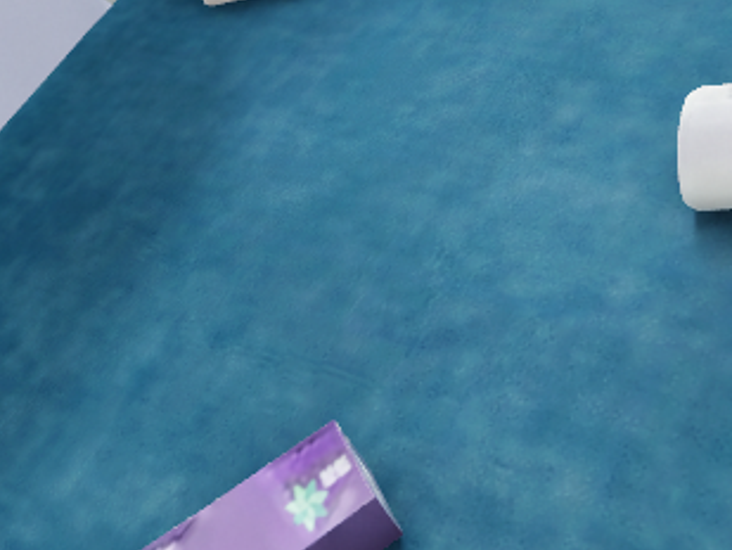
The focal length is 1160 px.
Operator: For pixel (510, 65) and pixel (100, 491), which is farther from the camera?
Robot: My answer is pixel (510, 65).
Operator: distance pixel (69, 136) and pixel (100, 491)
Robot: Roughly 30.1 centimetres.
Operator: Range to pixel (690, 458)?
Robot: It's about 46.2 centimetres away.
Operator: Estimate the distance from the camera to pixel (429, 224).
Robot: About 60.9 centimetres from the camera.
Operator: what is distance of pixel (69, 136) to the camera
Robot: It's 79.5 centimetres away.
Operator: Report the depth value at pixel (415, 231).
Robot: About 61.0 centimetres from the camera.
